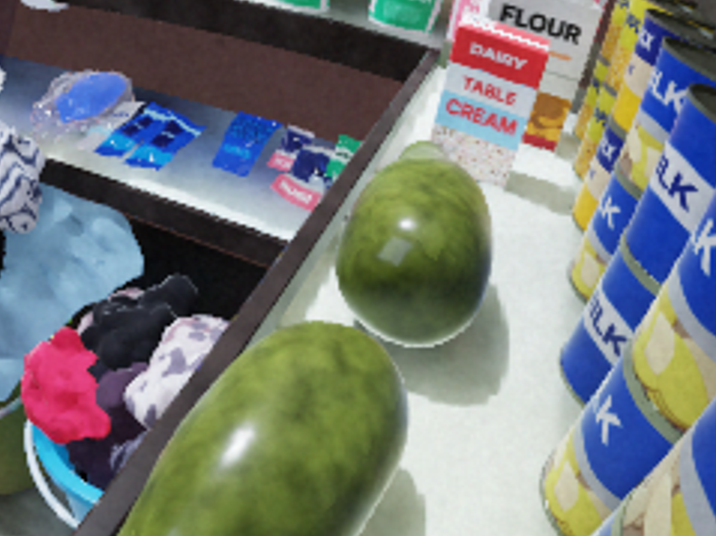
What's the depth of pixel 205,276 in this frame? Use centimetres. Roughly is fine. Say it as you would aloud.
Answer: one hundred twenty-one centimetres
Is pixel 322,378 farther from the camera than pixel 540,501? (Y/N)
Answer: N
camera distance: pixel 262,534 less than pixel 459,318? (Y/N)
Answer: Y
